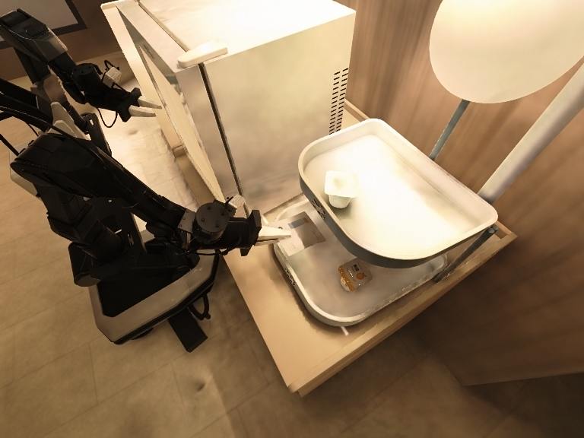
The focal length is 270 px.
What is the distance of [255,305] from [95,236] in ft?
1.468

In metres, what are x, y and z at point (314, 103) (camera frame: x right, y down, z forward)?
(0.051, -0.263, 0.617)

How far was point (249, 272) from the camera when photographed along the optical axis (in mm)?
720

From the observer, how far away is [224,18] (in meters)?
0.521

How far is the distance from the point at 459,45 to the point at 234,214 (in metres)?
0.484

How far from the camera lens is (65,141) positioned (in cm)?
41.3

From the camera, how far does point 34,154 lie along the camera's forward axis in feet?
1.315

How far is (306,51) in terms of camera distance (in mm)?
514

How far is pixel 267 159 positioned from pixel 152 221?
11.52 inches

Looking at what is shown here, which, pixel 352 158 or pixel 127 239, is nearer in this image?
pixel 352 158

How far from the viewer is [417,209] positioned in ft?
1.805

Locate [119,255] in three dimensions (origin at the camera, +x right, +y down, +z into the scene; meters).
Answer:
(-0.486, 0.102, 0.769)

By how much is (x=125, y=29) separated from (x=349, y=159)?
5.890 ft

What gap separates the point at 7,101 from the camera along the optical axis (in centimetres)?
66.3

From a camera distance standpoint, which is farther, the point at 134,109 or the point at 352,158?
the point at 134,109

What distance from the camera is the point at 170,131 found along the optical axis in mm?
1060

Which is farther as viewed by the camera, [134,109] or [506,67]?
[134,109]
